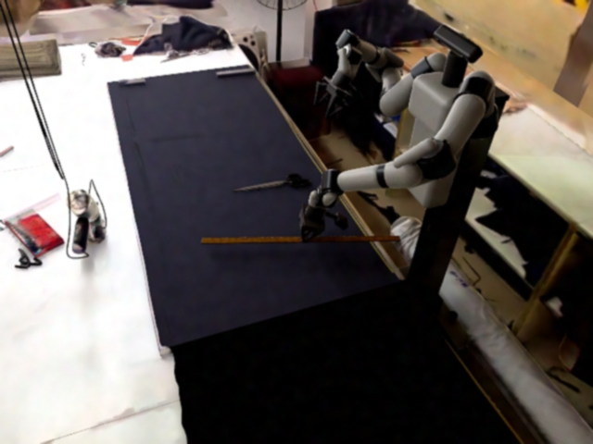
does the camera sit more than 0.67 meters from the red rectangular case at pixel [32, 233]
Yes

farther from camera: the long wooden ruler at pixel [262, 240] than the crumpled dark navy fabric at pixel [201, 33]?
No

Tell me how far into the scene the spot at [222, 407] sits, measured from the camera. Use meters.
About 1.2 meters from the camera.

